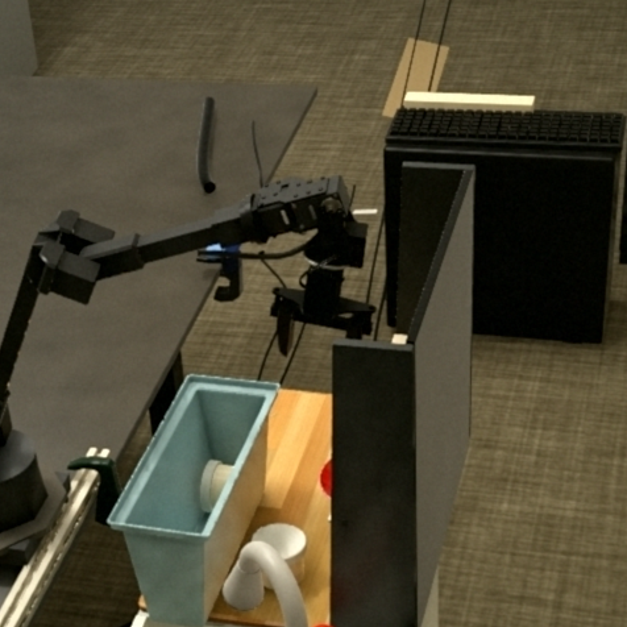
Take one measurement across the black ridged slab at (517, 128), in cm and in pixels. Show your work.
Physical span ≈ 44.6 cm
Opposite edges: (390, 124), (624, 133)
Apparent span = √((624 - 390)² + (133 - 124)²) = 234 px
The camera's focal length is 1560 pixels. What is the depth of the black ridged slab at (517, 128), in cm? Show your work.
Distance from the camera = focal length × physical span / apparent span = 1560 × 44.6 / 234 = 297.3 cm
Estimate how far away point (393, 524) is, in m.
1.441
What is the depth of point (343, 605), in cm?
152.0
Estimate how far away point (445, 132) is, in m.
3.042
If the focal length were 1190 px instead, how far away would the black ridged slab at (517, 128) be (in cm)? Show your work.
Distance from the camera = focal length × physical span / apparent span = 1190 × 44.6 / 234 = 226.8 cm
